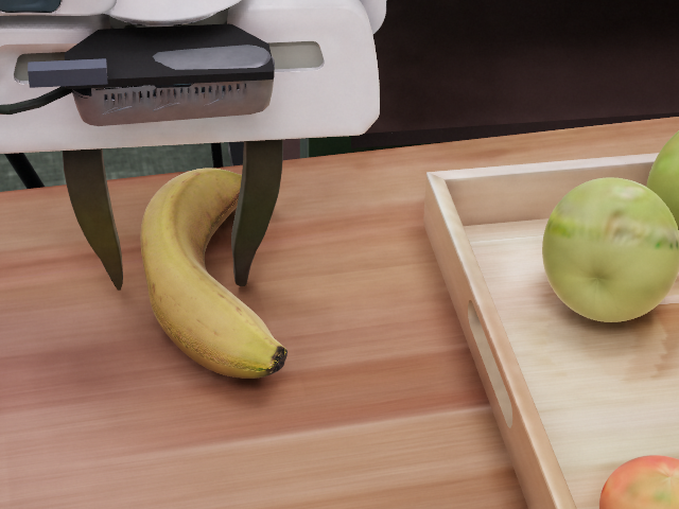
### What's the z-distance of the banana at pixel (166, 223) from the camera?
Options: 17.2 cm | 81.9 cm | 37.5 cm | 178.8 cm
81.9 cm

### Compute the depth of the spot at pixel (13, 458) in camera coordinates.
Options: 148.6 cm | 36.5 cm | 18.1 cm | 73.6 cm
73.6 cm

### From this vantage point, how far off is the spot at pixel (625, 452)?
Options: 226.1 cm | 129.5 cm | 74.2 cm
74.2 cm

### Could you estimate how far the spot at pixel (70, 471) is from the camera?
Options: 73.0 cm | 43.1 cm | 209.1 cm | 123.6 cm
73.0 cm

### What's the depth of the spot at pixel (469, 163) in this frame?
Options: 94.2 cm | 225.6 cm | 145.8 cm
94.2 cm

